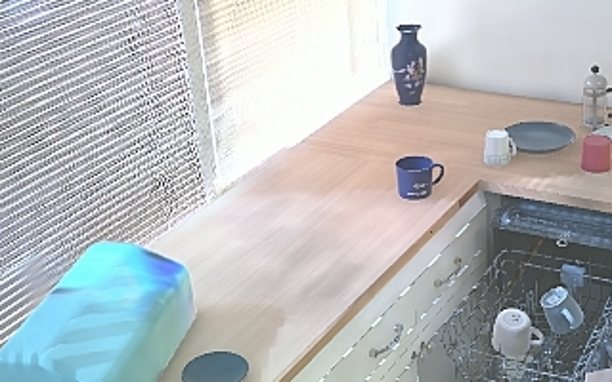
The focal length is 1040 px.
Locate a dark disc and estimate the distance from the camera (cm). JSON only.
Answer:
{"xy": [196, 371], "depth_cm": 211.0}

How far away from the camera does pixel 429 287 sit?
8.672 feet

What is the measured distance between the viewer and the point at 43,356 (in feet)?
6.231

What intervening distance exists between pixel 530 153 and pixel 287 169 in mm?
694

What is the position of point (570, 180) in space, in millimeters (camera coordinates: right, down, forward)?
(715, -29, 2779)

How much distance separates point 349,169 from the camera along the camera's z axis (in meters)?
2.961

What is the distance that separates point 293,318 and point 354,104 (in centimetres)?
129.4

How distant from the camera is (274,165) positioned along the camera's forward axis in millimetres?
3027

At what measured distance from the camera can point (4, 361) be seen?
190.5 cm

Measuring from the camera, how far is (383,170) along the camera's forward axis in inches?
115.40

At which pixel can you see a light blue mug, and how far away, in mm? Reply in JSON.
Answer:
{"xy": [567, 310], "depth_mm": 2606}

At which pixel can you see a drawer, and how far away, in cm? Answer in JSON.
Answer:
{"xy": [398, 325], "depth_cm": 249.7}

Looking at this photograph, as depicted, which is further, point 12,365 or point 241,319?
point 241,319

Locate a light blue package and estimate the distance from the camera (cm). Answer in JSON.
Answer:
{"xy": [43, 371], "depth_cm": 188.7}

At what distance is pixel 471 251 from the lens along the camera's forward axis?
2859 millimetres

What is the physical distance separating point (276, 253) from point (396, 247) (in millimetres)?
294

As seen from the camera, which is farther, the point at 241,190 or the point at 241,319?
the point at 241,190

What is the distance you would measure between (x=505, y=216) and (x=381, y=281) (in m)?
0.520

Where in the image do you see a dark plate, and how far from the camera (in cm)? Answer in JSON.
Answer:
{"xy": [526, 132], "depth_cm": 308.2}

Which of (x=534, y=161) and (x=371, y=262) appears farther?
(x=534, y=161)

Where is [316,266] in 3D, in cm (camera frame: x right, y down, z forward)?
(2.5, 17.9, 247.1)

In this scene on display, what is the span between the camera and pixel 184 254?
8.455 feet
